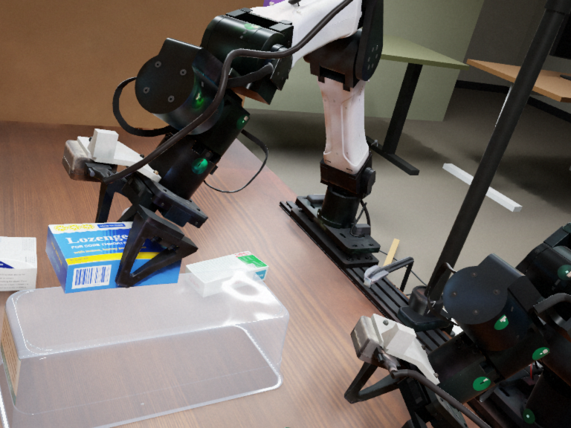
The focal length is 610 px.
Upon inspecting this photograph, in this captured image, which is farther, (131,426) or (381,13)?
(381,13)

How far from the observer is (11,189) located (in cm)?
103.3

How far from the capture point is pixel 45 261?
0.867 meters

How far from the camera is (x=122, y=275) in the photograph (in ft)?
1.915

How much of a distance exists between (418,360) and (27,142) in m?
0.962

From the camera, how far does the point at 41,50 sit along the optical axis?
1266 millimetres

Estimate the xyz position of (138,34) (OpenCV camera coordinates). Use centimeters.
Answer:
(-32.1, -39.3, 134.1)

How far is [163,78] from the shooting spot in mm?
520

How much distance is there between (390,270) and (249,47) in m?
0.527

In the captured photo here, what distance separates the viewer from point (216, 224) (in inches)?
42.75

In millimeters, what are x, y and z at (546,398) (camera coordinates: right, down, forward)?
(293, 207, 687)

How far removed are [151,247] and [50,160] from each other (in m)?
0.649

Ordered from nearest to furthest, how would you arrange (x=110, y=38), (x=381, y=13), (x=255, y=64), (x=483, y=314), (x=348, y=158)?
(x=483, y=314) < (x=255, y=64) < (x=381, y=13) < (x=348, y=158) < (x=110, y=38)

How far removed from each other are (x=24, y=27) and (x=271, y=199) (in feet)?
1.989

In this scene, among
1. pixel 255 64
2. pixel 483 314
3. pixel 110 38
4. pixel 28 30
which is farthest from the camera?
pixel 110 38

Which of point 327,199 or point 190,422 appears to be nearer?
point 190,422

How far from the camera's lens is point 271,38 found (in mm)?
580

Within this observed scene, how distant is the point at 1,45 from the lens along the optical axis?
122.8 cm

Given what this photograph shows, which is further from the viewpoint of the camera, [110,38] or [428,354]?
[110,38]

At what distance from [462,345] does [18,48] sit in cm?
107.6

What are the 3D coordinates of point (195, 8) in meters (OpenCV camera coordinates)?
(-0.201, -0.460, 1.372)

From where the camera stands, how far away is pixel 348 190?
3.450ft

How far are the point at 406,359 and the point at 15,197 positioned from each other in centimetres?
73.8
